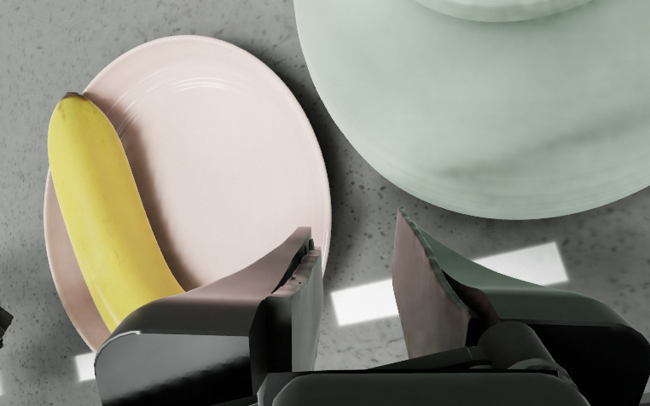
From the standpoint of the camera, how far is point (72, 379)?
28.8 centimetres

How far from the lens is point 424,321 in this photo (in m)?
0.082

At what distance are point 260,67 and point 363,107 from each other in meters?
0.084

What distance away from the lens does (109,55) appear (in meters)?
0.272

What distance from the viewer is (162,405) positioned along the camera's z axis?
2.16 inches

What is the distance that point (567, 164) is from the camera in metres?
0.114

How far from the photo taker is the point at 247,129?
0.225 metres

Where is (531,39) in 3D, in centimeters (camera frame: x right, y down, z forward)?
(5.0, -4.0, 9.6)

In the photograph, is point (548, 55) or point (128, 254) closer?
point (548, 55)

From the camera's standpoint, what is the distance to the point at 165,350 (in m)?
0.051

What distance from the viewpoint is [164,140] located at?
0.815ft

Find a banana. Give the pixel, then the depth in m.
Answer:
(101, 164), 0.224 m

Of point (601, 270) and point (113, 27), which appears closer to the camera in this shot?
point (601, 270)

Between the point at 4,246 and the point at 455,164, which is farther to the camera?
the point at 4,246

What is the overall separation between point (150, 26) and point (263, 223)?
0.149 metres

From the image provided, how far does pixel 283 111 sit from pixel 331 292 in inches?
3.81

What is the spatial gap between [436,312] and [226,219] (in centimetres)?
17.7

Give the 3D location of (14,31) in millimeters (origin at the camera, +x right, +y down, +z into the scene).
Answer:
(-231, -129, 309)
